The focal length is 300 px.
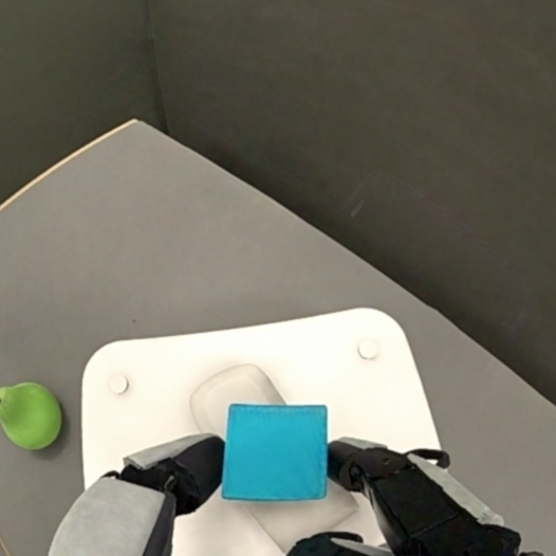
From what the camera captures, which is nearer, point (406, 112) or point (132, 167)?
point (406, 112)

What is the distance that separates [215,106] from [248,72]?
0.187m

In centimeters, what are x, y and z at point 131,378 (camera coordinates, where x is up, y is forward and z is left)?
(-7.6, 19.4, 10.6)

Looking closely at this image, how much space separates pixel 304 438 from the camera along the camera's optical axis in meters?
0.103

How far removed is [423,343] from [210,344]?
9.32 inches

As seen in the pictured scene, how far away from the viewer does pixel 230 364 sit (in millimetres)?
206

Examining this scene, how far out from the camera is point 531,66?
0.182 metres

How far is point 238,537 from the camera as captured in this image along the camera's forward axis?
0.140 meters

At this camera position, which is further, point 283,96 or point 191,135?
point 191,135

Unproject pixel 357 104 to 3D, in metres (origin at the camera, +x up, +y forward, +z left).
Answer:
(0.264, 0.396, -0.126)

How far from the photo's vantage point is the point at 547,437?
0.764ft

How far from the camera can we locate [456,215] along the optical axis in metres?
0.393

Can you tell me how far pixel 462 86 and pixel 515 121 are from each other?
7.8 cm

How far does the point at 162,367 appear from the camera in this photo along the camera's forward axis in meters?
0.201

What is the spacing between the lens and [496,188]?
0.316 metres

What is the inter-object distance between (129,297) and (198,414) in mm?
226

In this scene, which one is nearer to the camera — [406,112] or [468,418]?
[468,418]
